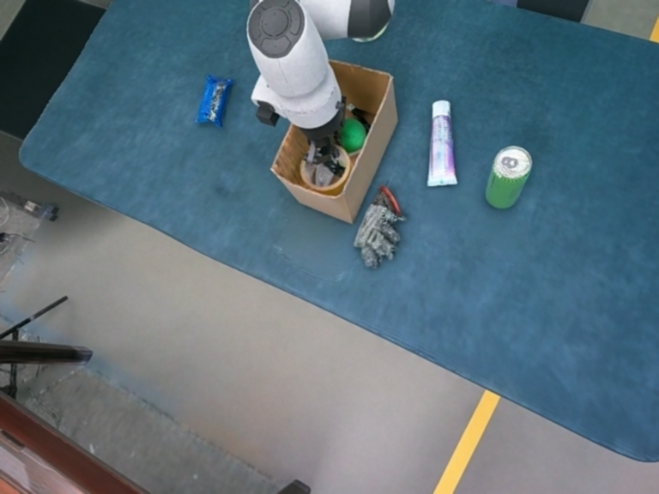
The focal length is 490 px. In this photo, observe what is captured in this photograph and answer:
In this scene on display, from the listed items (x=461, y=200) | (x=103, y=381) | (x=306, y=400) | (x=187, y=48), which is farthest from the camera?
(x=103, y=381)

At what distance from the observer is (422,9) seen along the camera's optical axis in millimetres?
1036

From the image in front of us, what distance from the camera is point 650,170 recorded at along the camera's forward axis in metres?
0.86

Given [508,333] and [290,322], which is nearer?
[508,333]

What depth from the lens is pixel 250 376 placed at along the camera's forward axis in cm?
167.8

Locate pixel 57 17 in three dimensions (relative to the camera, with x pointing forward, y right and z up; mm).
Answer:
(1645, -905, 765)

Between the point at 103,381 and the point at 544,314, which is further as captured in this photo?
the point at 103,381

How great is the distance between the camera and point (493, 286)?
86.6 centimetres

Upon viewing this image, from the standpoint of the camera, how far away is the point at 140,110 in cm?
111.8

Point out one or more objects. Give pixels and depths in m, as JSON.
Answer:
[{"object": "grey glove", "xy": [377, 215], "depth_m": 0.908}, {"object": "blue snack packet", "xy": [215, 90], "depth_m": 1.045}, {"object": "green drink can", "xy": [504, 195], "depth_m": 0.825}]

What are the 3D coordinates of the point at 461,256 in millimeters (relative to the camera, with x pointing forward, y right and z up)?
(891, 237, -16)

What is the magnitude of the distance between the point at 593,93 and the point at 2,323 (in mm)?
2120

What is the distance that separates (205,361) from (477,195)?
3.883 feet

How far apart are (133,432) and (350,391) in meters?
0.78

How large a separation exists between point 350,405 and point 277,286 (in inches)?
31.17

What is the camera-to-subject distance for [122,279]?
187.2 cm

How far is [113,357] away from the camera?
179.8 centimetres

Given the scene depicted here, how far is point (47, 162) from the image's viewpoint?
1.13 meters
